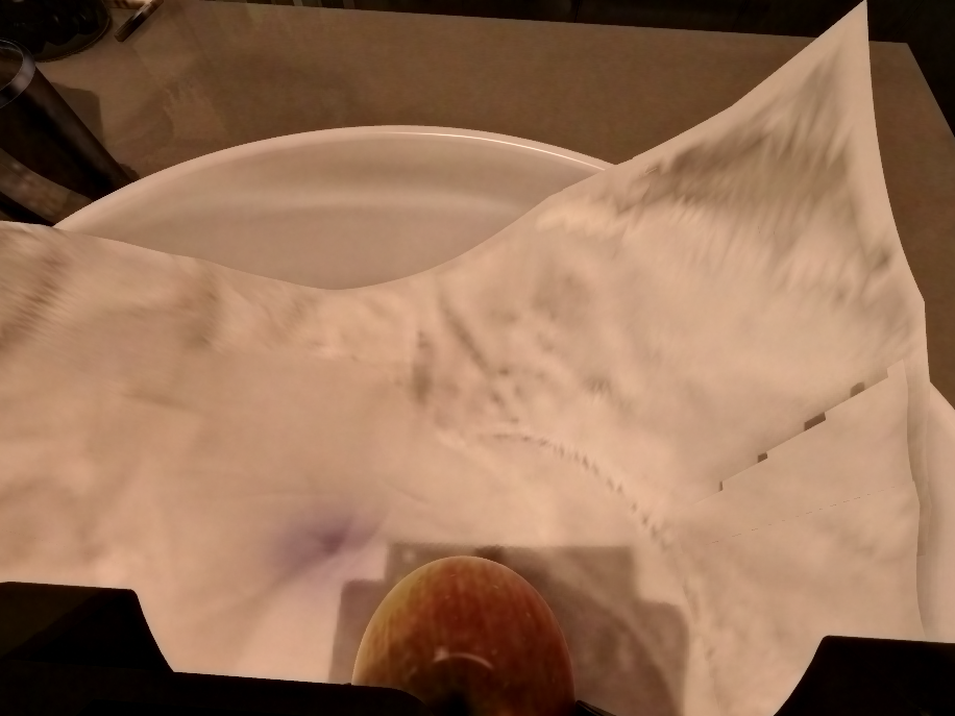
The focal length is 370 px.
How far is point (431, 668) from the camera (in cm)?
10.6
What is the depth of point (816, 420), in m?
0.09
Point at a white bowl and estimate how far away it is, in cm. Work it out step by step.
Pixel: (325, 188)
Opposite edges: (85, 234), (570, 186)
Span in pixels = sqrt((570 - 85)^2 + (234 - 186)^2) = 487 px
Physical span ≈ 13.7 cm
Distance = focal length * physical span / span in pixels = 370 * 13.7 / 487 = 10.4 cm
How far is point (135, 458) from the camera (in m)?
0.14
